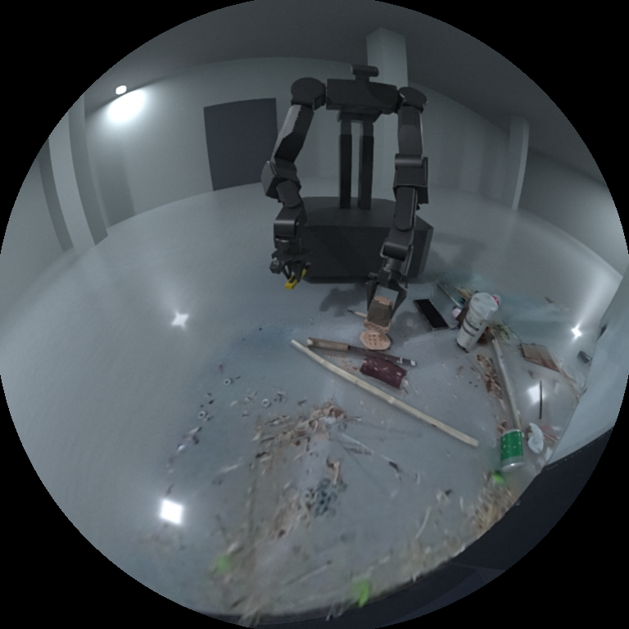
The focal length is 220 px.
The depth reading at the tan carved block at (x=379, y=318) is fifty-five centimetres.
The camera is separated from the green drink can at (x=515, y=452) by twenty-eight centimetres.
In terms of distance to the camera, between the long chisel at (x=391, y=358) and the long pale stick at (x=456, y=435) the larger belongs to the long chisel.
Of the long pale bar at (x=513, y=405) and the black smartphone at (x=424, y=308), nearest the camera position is the long pale bar.
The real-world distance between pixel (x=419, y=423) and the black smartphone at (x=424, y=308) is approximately forty-five centimetres.
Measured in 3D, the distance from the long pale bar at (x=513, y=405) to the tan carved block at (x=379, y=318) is forty-nine centimetres.
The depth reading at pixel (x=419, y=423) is forty-four centimetres.
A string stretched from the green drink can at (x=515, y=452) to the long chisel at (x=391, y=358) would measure forty-four centimetres.
